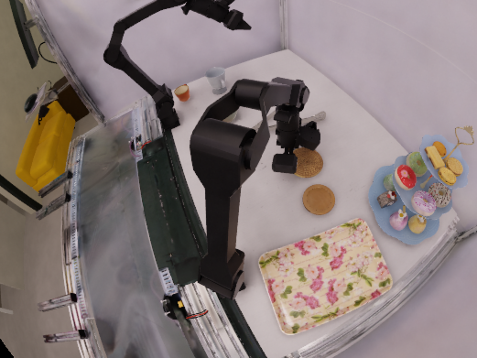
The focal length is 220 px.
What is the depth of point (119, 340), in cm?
36.5
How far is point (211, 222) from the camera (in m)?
0.302
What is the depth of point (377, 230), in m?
0.507
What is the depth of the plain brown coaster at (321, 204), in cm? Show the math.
True span ≈ 9.0 cm
Opposite edges: (307, 188), (330, 211)
Span in the image = √((330 - 307)² + (211 - 188)²) = 33 px
Distance from the camera = focal length · true span / span in the image = 220 · 9.0 / 33 = 60.0 cm
